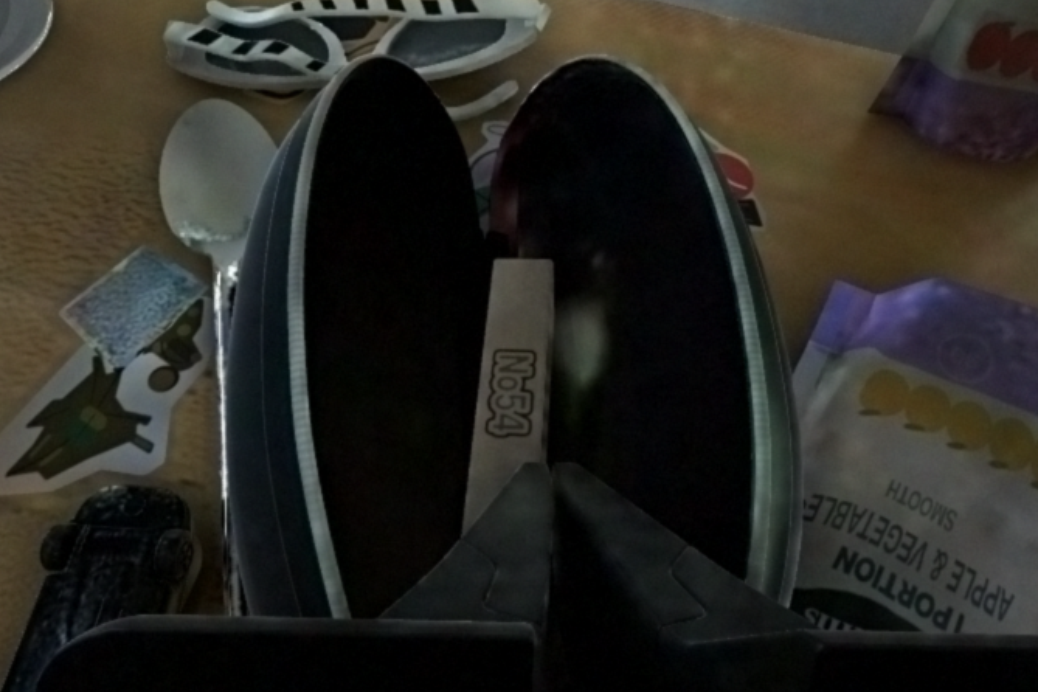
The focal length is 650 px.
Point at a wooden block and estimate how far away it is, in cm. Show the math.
Pixel: (508, 425)
Opposite edges: (477, 394), (548, 403)
Size in the image = sqrt((548 - 477)^2 + (403 - 394)^2) = 72 px
Real size: about 1.6 cm
Depth = focal length * real size / size in the image = 650 * 1.6 / 72 = 14.4 cm
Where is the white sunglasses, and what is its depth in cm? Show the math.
Pixel: (491, 31)
Opposite edges: (167, 49), (541, 31)
Size in the image = sqrt((541 - 167)^2 + (49 - 31)^2) = 374 px
Real size: about 12.5 cm
Depth = focal length * real size / size in the image = 650 * 12.5 / 374 = 21.7 cm
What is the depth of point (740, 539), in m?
0.12
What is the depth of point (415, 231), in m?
0.19
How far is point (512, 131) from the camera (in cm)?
19.2
